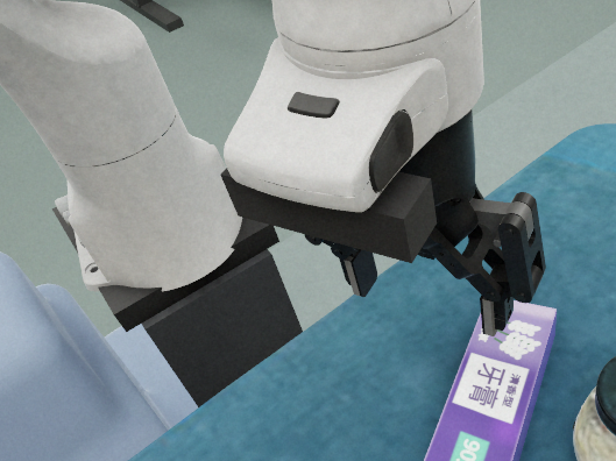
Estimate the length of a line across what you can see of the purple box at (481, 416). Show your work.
Real span ≈ 6.1 cm
Edge pixels: (444, 406), (527, 429)
Apparent span = √((527 − 444)² + (429 − 406)²) = 86 px
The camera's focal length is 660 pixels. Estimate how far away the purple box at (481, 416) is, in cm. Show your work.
Depth = focal length × real span / apparent span = 660 × 6.1 / 86 = 46.8 cm
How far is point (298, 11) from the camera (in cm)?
25.3
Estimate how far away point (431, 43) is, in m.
0.256
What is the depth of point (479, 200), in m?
0.346
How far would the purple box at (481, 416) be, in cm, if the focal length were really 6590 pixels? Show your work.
Depth = focal length × real span / apparent span = 6590 × 6.1 / 86 = 467.4 cm
